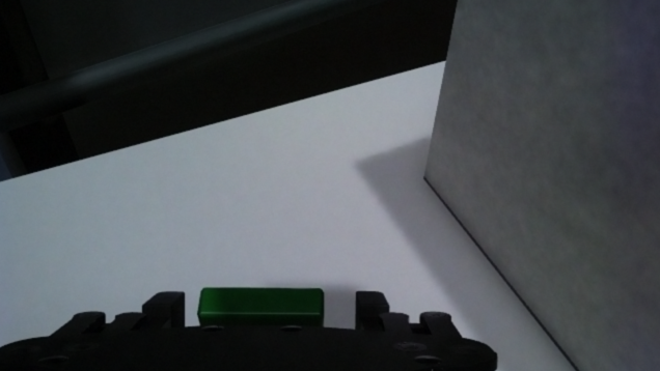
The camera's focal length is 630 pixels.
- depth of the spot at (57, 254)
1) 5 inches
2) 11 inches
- 2
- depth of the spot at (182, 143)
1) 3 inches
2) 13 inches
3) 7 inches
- 2
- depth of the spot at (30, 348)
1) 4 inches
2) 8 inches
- 1
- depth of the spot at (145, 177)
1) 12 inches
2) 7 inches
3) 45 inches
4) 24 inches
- 1
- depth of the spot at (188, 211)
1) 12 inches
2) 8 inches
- 1
